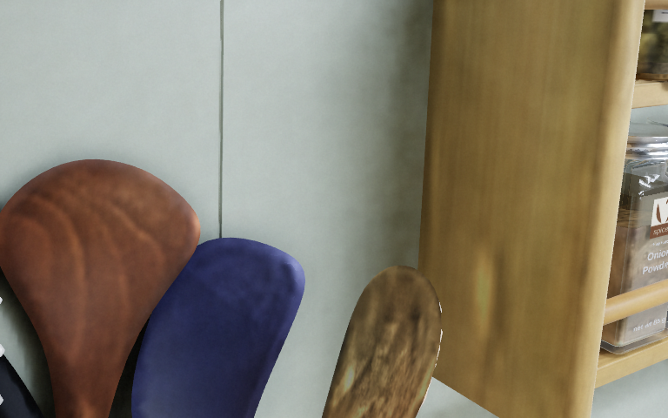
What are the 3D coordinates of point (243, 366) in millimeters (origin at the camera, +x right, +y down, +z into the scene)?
(-34, 60, 304)

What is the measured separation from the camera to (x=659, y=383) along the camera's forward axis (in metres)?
0.54

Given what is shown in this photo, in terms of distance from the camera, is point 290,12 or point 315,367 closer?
point 290,12

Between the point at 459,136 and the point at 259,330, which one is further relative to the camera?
the point at 459,136

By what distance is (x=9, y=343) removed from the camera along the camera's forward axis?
0.907 ft

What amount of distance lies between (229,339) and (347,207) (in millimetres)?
81

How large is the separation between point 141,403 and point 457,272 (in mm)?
149

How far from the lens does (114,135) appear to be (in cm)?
28.0

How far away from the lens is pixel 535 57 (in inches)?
11.97

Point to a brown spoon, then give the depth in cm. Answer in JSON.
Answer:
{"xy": [77, 243], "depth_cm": 27.8}

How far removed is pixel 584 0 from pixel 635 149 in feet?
0.34

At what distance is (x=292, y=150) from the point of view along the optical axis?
0.32 m

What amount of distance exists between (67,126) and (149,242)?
51mm

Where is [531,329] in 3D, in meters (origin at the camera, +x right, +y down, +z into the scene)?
(0.080, 0.049, 0.325)

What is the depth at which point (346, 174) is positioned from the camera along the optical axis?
0.34m

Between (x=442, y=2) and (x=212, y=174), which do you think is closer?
(x=212, y=174)

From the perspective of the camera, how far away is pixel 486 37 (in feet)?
1.06

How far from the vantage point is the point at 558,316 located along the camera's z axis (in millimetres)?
312

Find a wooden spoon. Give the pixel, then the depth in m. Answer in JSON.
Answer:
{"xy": [410, 315], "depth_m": 0.262}
